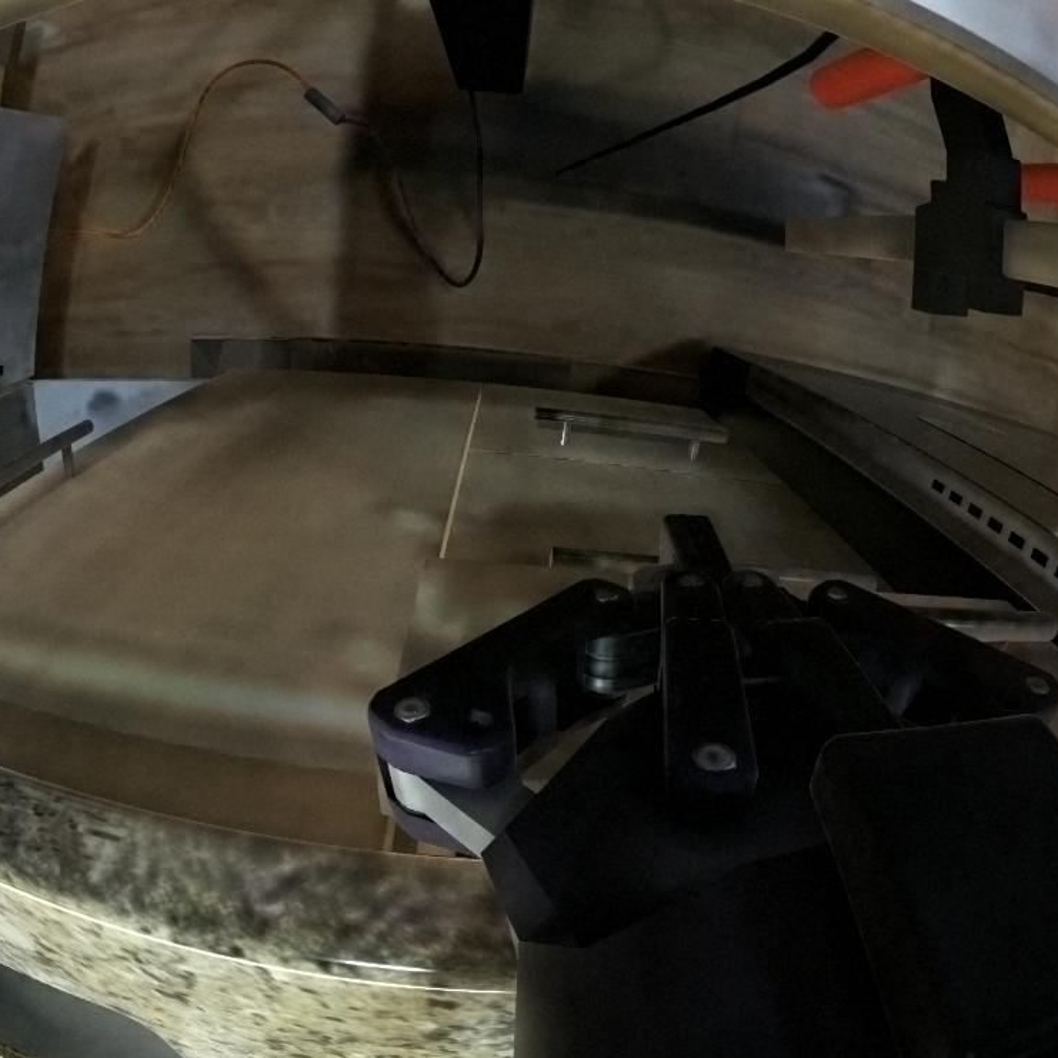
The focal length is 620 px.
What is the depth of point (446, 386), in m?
0.749
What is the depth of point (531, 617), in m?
0.115
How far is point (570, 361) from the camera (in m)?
0.859
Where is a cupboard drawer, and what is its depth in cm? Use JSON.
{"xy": [693, 449], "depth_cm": 59.2}
